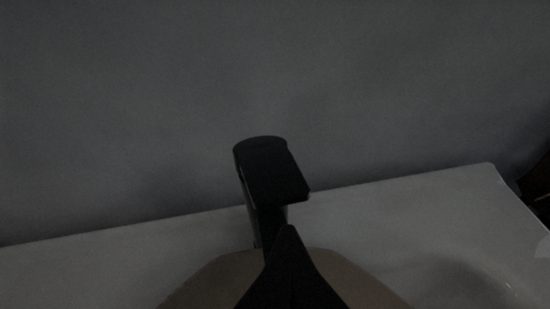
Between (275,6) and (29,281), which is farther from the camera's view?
(29,281)

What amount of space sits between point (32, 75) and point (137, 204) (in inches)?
8.49

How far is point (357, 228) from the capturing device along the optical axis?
13.39 inches

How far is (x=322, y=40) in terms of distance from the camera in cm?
24.1

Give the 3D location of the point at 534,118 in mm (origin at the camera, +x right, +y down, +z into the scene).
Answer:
(385, -54, 384)

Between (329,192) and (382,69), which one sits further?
(329,192)

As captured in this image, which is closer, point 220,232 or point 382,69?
point 382,69

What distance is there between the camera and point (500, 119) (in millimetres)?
374

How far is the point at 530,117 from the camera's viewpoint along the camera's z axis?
0.381 metres

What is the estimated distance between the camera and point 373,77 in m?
0.281

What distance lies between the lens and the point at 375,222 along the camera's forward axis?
1.131ft

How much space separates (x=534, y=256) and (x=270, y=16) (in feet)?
1.329

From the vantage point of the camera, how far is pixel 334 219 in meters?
0.350

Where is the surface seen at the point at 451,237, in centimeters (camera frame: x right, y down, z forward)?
(22.4, 10.5, 32.8)

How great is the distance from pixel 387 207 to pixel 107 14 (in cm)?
37.3

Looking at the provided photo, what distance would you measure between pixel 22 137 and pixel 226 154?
0.209 meters

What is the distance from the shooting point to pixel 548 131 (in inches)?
16.46
